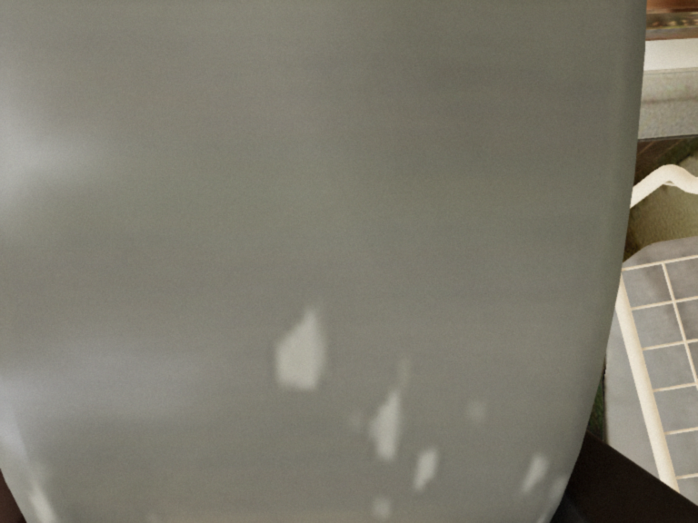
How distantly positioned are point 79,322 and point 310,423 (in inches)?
0.74

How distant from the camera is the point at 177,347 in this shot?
0.164 ft

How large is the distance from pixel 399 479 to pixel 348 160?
0.095 feet

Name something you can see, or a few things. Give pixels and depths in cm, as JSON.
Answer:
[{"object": "white wire basket", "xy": [627, 320], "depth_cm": 60.5}]

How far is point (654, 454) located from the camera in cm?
58.0

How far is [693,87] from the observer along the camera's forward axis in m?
1.268

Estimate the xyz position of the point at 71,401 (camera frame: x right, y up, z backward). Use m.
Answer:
(-0.021, -0.010, -0.051)

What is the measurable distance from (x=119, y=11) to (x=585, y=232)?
34 millimetres

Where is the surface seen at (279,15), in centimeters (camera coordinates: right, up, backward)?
(-0.4, 1.5, -4.4)

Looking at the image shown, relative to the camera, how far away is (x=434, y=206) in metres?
0.047

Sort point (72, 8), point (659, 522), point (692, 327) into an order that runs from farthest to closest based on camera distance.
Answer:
point (692, 327) > point (659, 522) > point (72, 8)

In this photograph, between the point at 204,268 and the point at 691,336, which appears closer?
the point at 204,268

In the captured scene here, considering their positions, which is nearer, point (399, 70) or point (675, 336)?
point (399, 70)

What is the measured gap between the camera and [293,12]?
4.4 centimetres

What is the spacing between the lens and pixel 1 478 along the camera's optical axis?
0.075m

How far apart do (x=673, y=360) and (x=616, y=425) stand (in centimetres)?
8.5

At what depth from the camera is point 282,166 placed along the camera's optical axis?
0.150ft

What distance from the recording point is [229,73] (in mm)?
44
